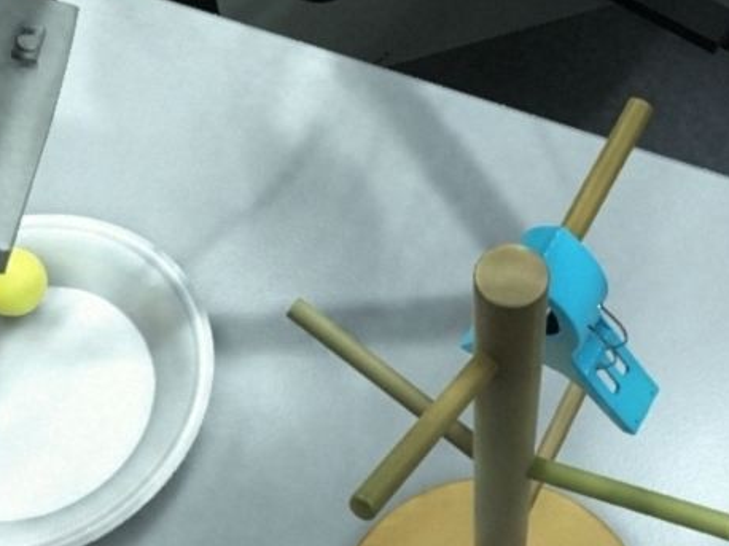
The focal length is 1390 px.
Point (478, 511) sits 56.0 cm from the camera.
From the lens, point (204, 397) is about 76.6 cm away.
The actual distance between the blue clip located at (580, 325) and point (575, 365) is close to 3.9 cm.
The blue clip located at (580, 325) has a depth from the camera of 46.0 cm.
Of point (91, 519) and point (382, 365), the more remote from the camera is point (91, 519).
Of point (120, 284) and point (357, 505), the shallower in depth is point (357, 505).
The 3D distance between point (478, 511) and point (91, 519) comes to 25.8 cm.
